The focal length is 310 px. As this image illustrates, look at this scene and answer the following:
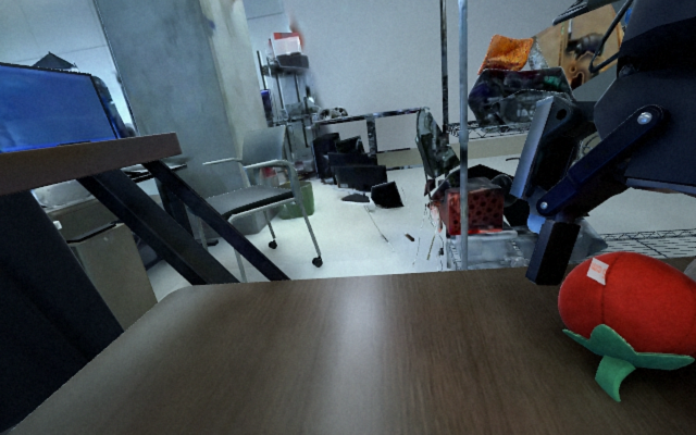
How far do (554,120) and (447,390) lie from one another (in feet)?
0.501

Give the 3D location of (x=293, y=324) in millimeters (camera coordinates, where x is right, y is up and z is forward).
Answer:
(-36, -70, 203)

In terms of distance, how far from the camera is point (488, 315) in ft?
0.613

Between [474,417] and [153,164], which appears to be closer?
[474,417]

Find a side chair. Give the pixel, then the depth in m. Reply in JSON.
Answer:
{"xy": [269, 139], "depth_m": 1.781}

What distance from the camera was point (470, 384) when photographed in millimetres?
144

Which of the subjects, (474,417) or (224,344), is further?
(224,344)

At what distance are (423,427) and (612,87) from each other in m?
0.178

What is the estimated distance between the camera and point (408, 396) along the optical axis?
143 mm

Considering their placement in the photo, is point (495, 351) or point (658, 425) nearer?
point (658, 425)

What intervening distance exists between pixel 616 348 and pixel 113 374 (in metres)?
0.256

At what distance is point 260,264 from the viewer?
0.260 meters

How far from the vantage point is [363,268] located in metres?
1.762

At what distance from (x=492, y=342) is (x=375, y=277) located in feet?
0.322

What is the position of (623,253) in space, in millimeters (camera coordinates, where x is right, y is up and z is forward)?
(124, -16, 139)

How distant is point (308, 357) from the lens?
0.174 metres

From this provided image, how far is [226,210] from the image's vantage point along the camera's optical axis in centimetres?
149.5

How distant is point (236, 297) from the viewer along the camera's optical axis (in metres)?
0.245

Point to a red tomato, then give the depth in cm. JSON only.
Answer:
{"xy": [635, 310], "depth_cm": 12.2}
